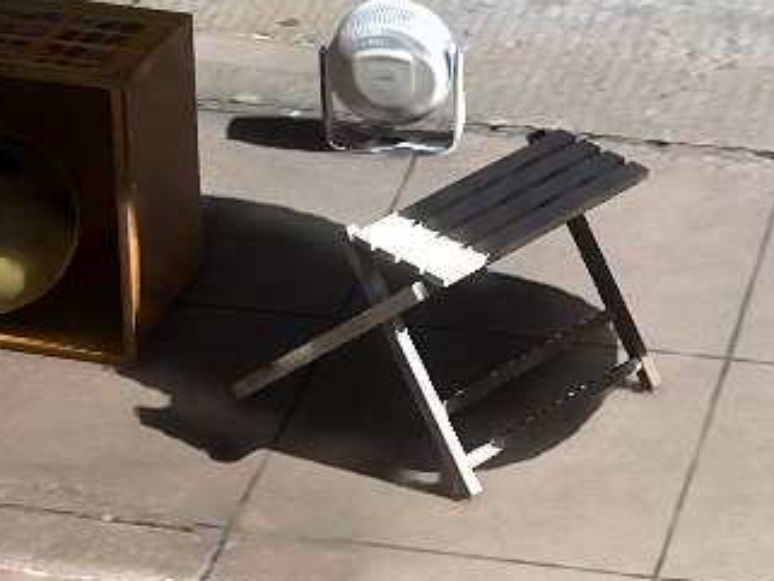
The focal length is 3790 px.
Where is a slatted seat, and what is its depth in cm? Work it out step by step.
Pixel: (507, 215)
Edge pixels: (398, 210), (531, 433)
Size in pixels = √((531 − 398)² + (433 − 210)²) = 260 px
Physical size ≈ 31.6 cm
Distance from the camera = focal length × physical size ÷ size in pixels = 3790 × 31.6 ÷ 260 = 460.6 cm
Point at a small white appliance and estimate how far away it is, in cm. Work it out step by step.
Pixel: (399, 80)
Edge pixels: (321, 77), (462, 77)
Size in pixels = 462 − 321 = 141 px
Physical size ≈ 19.5 cm
Distance from the camera = focal length × physical size ÷ size in pixels = 3790 × 19.5 ÷ 141 = 524.1 cm
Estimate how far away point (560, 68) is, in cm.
536.4
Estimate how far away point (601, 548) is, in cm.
434.1
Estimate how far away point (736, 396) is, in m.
4.637
